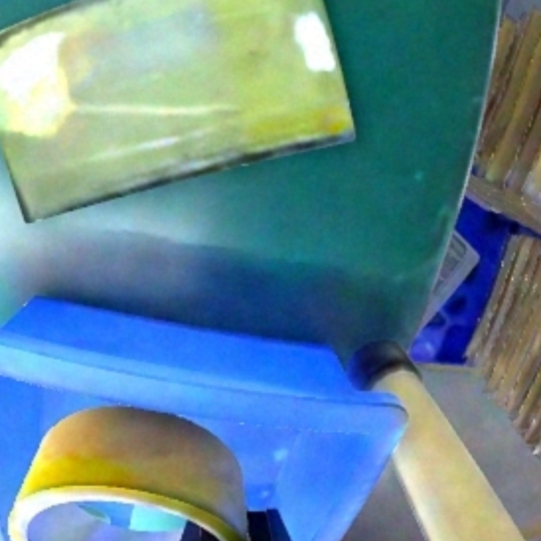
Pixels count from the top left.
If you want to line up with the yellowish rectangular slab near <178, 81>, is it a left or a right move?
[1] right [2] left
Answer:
2
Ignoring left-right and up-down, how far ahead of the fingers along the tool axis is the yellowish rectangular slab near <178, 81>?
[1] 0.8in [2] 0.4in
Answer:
1
